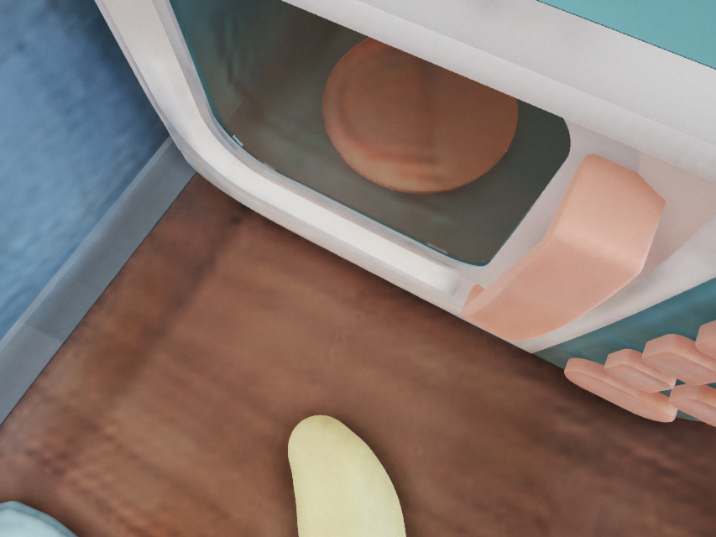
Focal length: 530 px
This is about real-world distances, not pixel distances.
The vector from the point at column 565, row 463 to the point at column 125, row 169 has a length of 0.216 m.
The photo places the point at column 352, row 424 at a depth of 0.206 m.
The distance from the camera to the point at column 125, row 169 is 0.227 m.
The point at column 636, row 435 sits 0.207 m from the camera.
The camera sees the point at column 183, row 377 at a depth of 0.210 m.
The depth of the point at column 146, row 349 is 0.214 m.
